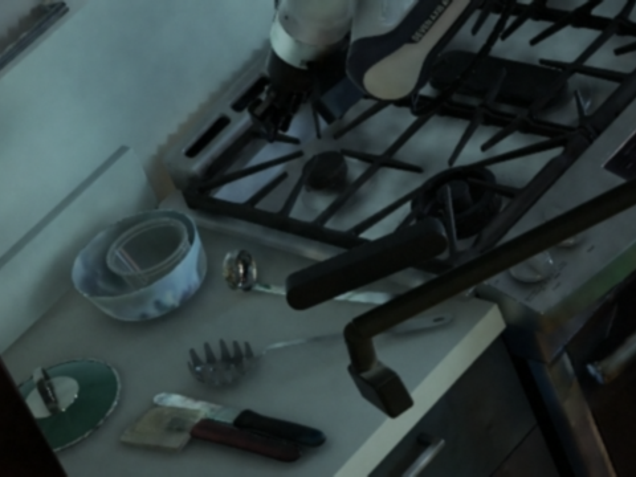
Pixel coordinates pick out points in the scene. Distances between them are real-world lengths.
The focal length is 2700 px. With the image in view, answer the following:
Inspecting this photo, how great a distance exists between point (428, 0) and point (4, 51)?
1.596 ft

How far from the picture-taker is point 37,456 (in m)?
2.51

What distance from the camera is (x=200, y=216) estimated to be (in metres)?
3.63

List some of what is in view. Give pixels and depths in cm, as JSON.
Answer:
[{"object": "pasta server", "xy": [217, 379], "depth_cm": 334.5}, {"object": "dark-handled utensil", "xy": [282, 427], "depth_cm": 320.1}, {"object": "scraper", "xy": [145, 429], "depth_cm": 331.2}]

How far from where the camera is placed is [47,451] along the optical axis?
252.3 centimetres

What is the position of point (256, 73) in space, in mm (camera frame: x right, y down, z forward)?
(-86, -229, 3750)

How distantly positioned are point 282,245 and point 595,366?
17.96 inches

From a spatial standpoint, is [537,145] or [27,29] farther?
[537,145]

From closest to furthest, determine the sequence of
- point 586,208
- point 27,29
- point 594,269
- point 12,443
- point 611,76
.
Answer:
1. point 12,443
2. point 586,208
3. point 27,29
4. point 594,269
5. point 611,76

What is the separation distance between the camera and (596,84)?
11.873 ft

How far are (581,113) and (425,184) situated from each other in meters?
0.22

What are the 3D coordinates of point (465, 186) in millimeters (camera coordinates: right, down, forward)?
(189, -67, 3458)

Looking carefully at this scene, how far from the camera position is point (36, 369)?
3405 millimetres

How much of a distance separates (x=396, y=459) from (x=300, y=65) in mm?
492

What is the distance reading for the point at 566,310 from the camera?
3.25 m

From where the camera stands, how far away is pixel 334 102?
327.0cm

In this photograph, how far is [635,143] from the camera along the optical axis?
11.140ft

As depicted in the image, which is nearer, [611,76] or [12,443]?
[12,443]
